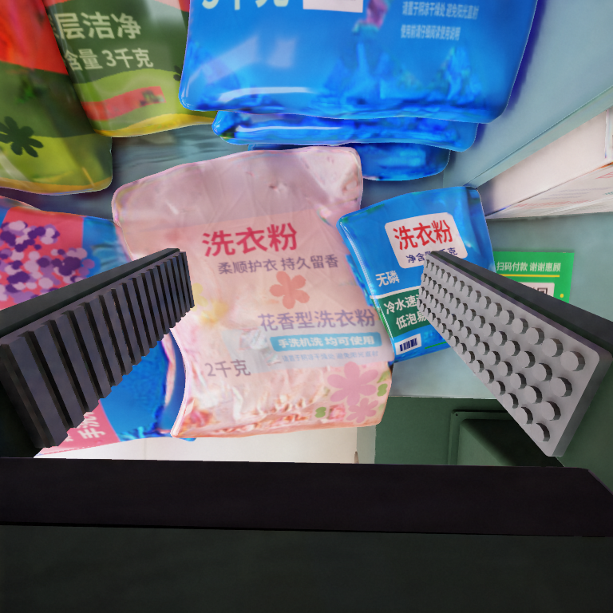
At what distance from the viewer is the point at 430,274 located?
0.10m

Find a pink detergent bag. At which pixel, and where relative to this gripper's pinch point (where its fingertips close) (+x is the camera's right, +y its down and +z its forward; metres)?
[278,215], offset (-0.029, -0.083, 0.182)

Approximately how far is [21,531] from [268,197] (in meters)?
0.32

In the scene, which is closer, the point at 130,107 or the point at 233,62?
the point at 233,62

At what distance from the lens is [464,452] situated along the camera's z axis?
25.43 inches

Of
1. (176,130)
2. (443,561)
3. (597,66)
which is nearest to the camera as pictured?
(443,561)

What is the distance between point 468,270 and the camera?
0.08 metres

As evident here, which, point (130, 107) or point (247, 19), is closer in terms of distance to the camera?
point (247, 19)

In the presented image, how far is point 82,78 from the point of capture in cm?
29.4

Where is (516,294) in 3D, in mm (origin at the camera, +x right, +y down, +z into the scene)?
(46, -3, 61)

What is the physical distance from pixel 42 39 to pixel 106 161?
122 mm

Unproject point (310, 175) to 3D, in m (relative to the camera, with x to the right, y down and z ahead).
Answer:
(0.004, -0.144, 0.307)

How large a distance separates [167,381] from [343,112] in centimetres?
32.7

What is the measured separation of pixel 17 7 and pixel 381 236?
375 mm

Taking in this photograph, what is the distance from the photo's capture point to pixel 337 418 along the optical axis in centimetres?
35.3

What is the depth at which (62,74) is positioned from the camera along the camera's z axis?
0.942ft

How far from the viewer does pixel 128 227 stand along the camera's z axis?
0.30m

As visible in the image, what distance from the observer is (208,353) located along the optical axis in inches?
11.59
